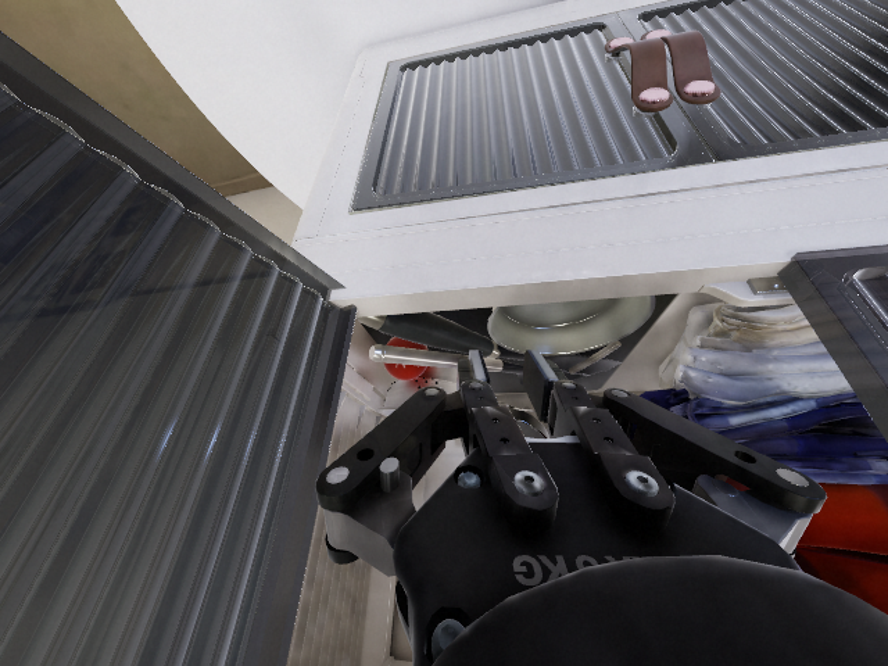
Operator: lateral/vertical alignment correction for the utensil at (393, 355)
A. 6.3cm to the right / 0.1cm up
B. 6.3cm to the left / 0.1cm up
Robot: B
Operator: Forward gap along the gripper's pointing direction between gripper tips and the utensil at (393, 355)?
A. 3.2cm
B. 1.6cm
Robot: B
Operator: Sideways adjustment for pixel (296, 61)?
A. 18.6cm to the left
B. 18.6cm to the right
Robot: A
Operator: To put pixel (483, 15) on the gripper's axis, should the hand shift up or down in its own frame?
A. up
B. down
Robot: A
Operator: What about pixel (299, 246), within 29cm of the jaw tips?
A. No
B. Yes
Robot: B
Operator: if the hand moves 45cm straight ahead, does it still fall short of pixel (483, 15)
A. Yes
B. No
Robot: B
